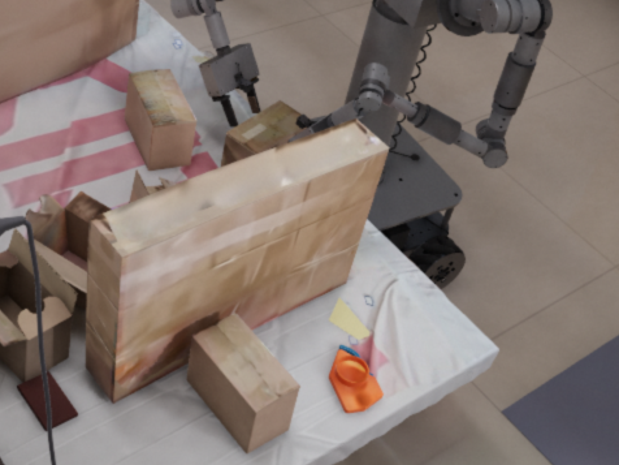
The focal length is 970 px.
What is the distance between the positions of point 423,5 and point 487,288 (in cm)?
108.1

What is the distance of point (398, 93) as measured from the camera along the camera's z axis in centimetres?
261.9

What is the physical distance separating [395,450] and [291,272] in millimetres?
755

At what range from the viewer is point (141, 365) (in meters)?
1.895

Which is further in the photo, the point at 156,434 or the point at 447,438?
the point at 447,438

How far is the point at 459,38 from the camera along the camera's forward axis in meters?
4.106

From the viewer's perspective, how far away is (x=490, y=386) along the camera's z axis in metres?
2.791

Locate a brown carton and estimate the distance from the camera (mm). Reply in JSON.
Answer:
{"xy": [148, 99], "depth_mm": 2378}

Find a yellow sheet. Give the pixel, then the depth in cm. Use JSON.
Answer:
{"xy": [346, 314], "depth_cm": 220.4}

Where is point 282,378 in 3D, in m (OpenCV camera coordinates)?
(-0.051, 0.279, 1.853)

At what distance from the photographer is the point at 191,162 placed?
8.109 ft

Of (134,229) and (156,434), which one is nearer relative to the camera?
(134,229)

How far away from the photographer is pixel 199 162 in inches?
97.54

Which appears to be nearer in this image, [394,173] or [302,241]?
[302,241]

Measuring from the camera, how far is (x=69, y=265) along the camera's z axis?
77.39 inches

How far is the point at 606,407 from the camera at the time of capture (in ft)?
9.242

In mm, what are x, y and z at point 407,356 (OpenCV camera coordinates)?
(218, 274, 2154)

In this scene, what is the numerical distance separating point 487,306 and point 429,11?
1050 millimetres

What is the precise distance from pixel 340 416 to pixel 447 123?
0.716 meters
